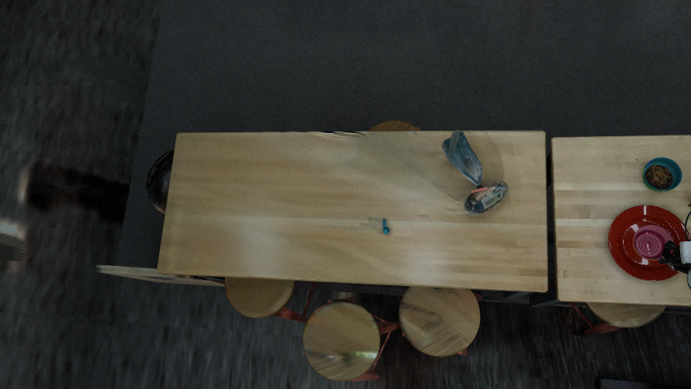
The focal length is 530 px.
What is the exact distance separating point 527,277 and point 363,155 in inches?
29.75

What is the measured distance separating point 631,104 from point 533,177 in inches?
53.37

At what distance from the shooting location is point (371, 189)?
2.063 meters

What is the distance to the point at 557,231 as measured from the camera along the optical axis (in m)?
1.893

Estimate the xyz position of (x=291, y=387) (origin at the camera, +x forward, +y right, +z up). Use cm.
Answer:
(287.1, -29.1, -102.9)

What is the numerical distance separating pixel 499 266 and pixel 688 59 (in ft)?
6.353

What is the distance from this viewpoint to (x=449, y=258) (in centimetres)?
194.5

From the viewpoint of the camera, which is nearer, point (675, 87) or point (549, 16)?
point (675, 87)

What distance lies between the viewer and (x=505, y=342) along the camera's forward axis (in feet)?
8.938

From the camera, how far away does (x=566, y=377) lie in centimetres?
263.2

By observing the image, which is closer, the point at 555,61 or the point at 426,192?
the point at 426,192

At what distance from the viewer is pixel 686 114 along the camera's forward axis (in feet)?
9.276

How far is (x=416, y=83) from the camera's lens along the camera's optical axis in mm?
3162

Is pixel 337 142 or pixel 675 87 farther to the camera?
pixel 675 87

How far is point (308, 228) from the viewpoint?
2.076 meters

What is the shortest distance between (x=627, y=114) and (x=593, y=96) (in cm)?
19.9

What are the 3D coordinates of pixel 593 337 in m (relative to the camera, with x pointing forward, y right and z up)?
(2.652, 1.234, -0.712)

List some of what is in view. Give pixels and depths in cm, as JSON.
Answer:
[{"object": "stool", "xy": [451, 320], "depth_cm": 219.7}, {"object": "blue bowl", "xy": [672, 167], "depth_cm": 183.5}]
